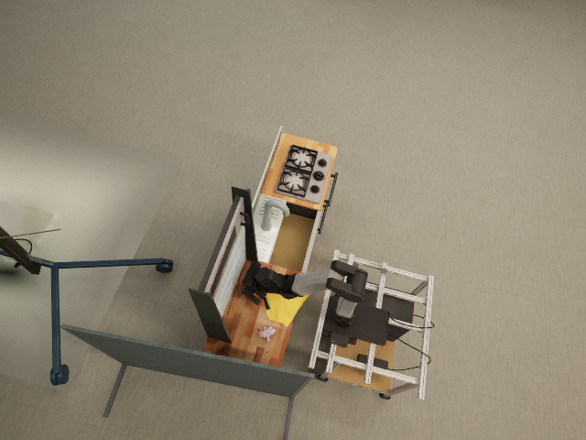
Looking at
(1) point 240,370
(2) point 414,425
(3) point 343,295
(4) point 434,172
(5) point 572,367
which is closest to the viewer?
(3) point 343,295

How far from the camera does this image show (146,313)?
6.696 feet

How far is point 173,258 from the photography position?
2.197m

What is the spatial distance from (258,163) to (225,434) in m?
1.549

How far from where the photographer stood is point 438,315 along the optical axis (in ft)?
7.133

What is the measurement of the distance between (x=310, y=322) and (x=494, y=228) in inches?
52.56

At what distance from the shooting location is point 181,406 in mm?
1848

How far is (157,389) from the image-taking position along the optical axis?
1874 millimetres

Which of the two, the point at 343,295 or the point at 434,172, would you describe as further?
the point at 434,172

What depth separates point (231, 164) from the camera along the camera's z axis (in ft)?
8.342

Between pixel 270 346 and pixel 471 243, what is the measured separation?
1.534 m

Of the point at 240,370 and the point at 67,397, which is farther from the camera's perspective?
the point at 67,397

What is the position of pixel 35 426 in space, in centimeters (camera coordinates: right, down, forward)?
(-114.4, 91.6, 175.8)

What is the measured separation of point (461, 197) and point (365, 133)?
2.537ft

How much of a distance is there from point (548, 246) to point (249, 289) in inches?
79.74

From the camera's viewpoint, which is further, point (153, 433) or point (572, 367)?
point (572, 367)

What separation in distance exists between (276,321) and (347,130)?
1.666m

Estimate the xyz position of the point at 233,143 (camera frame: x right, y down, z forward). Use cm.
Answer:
(-39.3, -50.9, 262.8)

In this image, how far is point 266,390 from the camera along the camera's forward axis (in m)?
1.801

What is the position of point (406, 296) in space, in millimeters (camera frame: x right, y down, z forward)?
(479, 321, 1656)

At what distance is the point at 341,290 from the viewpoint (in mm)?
1181

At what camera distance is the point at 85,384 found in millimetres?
1856

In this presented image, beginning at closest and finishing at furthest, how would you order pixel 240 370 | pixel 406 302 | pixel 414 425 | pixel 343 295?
pixel 343 295, pixel 240 370, pixel 406 302, pixel 414 425
